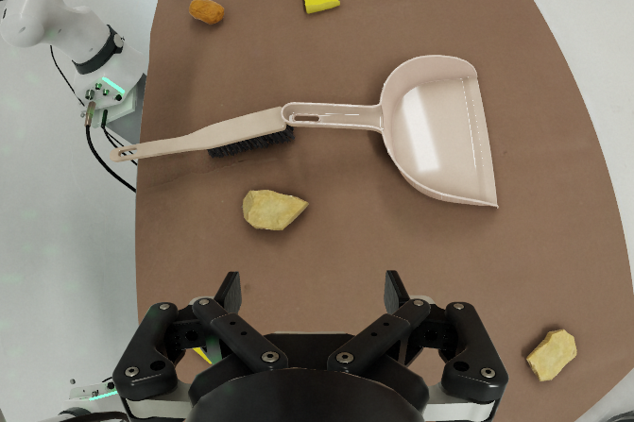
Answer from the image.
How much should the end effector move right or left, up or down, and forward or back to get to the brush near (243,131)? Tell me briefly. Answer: Estimate: 10 centimetres left, 8 centimetres up and 30 centimetres forward.
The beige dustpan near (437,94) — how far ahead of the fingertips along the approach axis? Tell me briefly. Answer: About 34 centimetres, forward only.
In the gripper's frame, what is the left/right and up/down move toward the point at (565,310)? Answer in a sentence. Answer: The alignment correction needed for the point at (565,310) in gripper coordinates is 35 centimetres right and 14 centimetres down.
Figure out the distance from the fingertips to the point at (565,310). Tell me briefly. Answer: Around 41 centimetres, I'd say.
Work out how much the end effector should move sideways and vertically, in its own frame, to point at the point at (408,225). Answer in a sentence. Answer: The in-plane displacement from the gripper axis to the point at (408,225) amounts to 13 centimetres right and 4 centimetres down.
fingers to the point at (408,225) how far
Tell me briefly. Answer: 28 centimetres.
